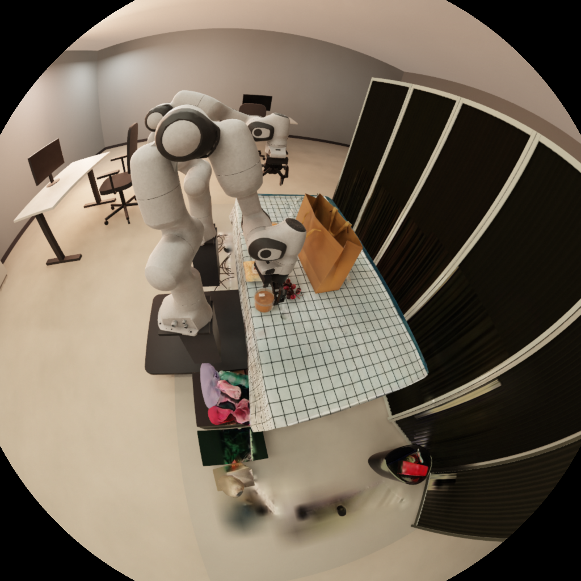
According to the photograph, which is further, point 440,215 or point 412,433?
point 412,433

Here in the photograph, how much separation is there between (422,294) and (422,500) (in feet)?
4.823

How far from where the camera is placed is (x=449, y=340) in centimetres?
90.9

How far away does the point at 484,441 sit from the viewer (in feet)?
2.226

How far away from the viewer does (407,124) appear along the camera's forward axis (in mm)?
1016

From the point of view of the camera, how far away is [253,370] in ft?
2.793

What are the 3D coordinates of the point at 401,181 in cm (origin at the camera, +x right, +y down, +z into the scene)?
(69.6, -68.2, 119.7)

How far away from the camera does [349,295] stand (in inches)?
40.62

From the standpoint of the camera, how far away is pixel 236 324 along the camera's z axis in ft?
4.771

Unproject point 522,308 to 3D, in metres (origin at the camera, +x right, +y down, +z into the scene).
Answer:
(0.872, 0.067, 0.533)

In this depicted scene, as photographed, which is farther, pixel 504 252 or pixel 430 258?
pixel 430 258

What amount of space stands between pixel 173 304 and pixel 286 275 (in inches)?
15.87

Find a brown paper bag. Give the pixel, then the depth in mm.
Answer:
(324, 262), 921 mm

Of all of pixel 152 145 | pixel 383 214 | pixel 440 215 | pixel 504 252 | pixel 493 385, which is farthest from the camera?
pixel 383 214

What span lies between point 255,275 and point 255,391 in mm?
485

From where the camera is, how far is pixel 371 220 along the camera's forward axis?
1576 millimetres

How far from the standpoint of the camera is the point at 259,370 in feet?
2.567

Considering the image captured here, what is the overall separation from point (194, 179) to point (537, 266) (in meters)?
1.343
